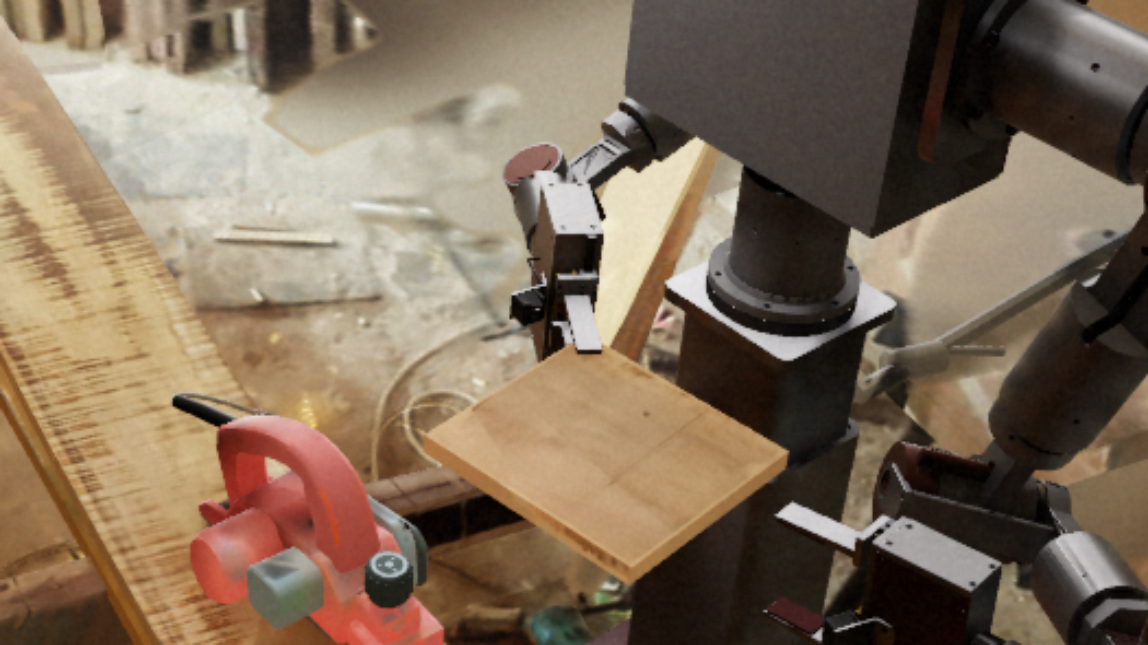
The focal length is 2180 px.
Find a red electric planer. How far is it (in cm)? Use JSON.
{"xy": [291, 567], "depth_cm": 173.7}
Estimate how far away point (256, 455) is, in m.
1.83
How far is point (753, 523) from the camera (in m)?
1.98
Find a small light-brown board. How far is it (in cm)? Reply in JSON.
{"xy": [665, 447], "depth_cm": 177.3}
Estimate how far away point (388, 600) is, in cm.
171.4
